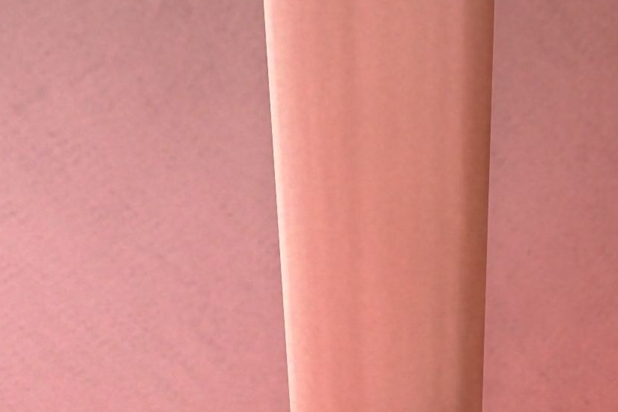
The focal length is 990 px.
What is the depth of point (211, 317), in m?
0.242
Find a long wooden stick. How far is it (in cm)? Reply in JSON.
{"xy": [404, 102], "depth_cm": 14.1}
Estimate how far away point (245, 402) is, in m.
0.252
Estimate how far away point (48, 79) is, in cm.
22.1
